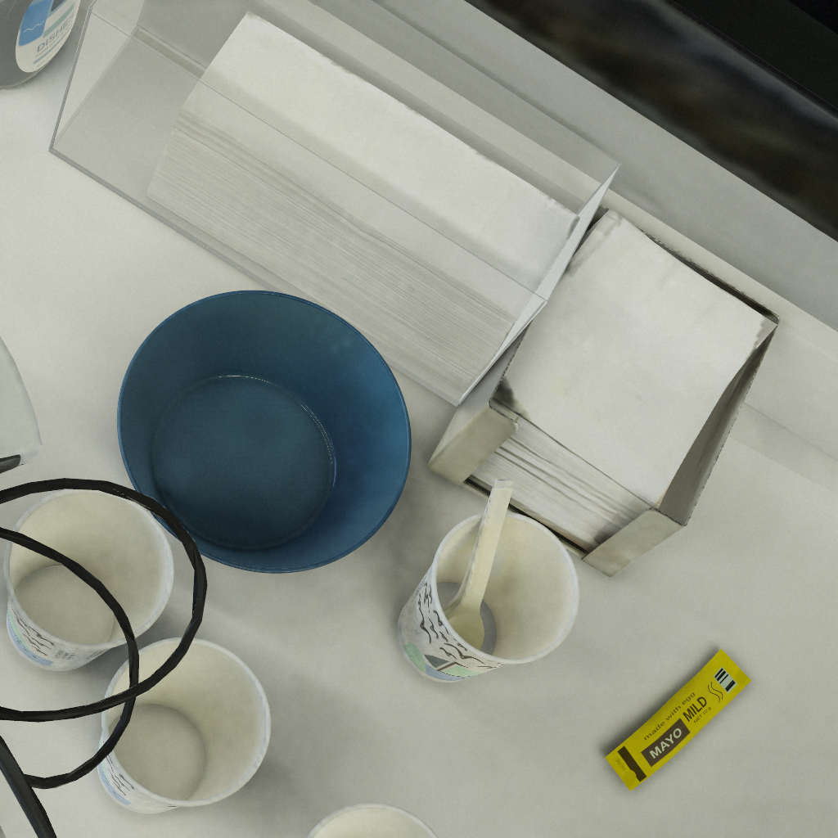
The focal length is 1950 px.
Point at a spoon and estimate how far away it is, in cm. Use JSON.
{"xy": [460, 595], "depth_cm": 113.9}
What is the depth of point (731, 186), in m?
1.169
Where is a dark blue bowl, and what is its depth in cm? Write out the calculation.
Location: (236, 371)
Edges: (159, 324), (373, 535)
Span in pixels = √((373 − 159)² + (535 − 324)²) = 301 px
Real span ≈ 17.6 cm
Distance from the camera = focal length × real span / span in pixels = 1950 × 17.6 / 301 = 114.0 cm
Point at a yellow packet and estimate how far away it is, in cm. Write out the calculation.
Location: (639, 756)
Edges: (662, 705), (693, 738)
Span in pixels = √((693 − 662)² + (738 − 705)²) = 45 px
Real span ≈ 2.8 cm
Distance from the camera = focal length × real span / span in pixels = 1950 × 2.8 / 45 = 121.3 cm
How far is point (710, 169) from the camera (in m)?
1.165
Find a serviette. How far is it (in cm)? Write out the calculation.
Location: (614, 400)
Edges: (569, 452), (689, 267)
Span in pixels = √((689 − 569)² + (452 − 267)²) = 221 px
Real span ≈ 13.8 cm
Distance from the camera = focal length × real span / span in pixels = 1950 × 13.8 / 221 = 121.8 cm
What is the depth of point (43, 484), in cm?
89.6
